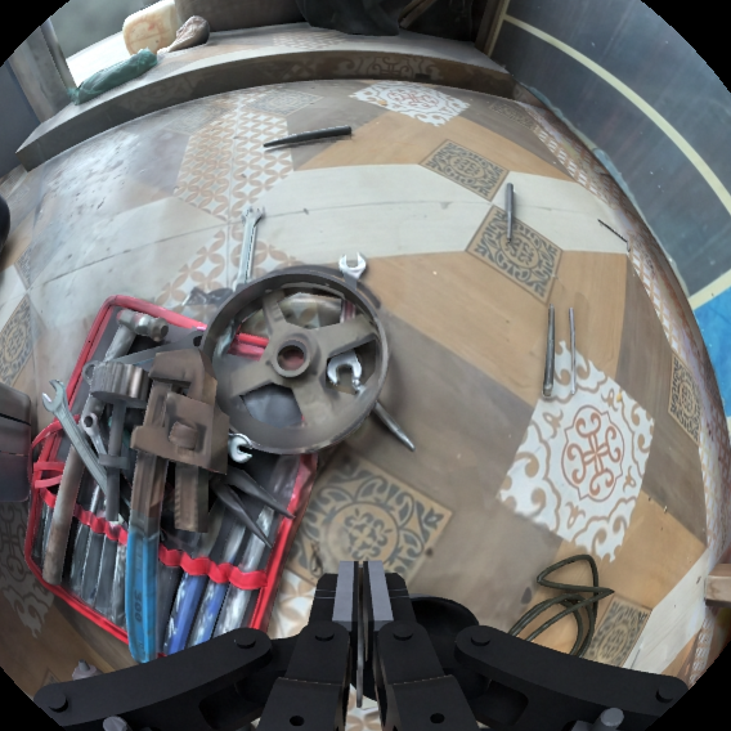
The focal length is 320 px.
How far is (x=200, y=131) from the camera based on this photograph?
0.38 meters

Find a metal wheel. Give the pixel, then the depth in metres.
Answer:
[303,353], 0.252 metres

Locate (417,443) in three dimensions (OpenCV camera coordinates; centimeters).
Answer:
(4.3, 6.3, 25.3)

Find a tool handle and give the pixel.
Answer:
(205,631)

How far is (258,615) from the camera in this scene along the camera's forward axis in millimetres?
183

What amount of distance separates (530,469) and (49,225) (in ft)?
2.41

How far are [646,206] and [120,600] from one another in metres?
0.80

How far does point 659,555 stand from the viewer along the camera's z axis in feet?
0.74

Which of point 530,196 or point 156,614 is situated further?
point 530,196

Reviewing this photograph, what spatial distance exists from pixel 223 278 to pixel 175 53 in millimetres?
817

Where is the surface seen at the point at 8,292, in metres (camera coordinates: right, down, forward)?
(-0.538, -0.112, 0.254)

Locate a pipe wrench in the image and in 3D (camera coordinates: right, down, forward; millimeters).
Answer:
(201,447), at (-107, 54, 186)

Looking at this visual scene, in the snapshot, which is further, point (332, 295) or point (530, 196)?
point (530, 196)

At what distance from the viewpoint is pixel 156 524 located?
181mm

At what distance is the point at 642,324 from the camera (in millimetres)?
333

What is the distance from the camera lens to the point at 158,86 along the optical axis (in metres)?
0.37

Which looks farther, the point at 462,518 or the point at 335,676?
the point at 462,518

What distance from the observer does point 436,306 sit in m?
0.30

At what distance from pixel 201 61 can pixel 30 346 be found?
2.106 ft

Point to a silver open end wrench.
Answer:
[70, 424]

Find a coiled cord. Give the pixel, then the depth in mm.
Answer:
(560, 600), 200 mm

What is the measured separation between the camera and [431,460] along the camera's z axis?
24.9cm
